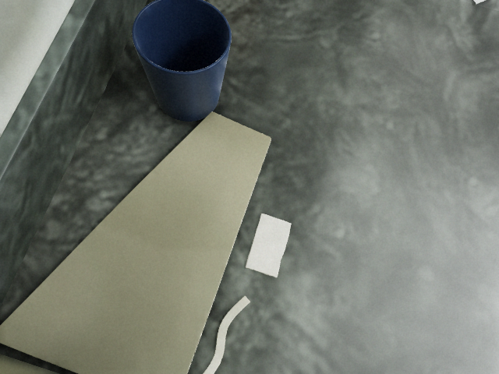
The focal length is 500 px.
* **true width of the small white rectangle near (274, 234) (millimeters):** 33
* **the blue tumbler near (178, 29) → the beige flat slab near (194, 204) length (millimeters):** 176
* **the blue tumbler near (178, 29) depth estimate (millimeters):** 501
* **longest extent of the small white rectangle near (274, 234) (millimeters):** 57
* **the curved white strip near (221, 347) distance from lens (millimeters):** 460
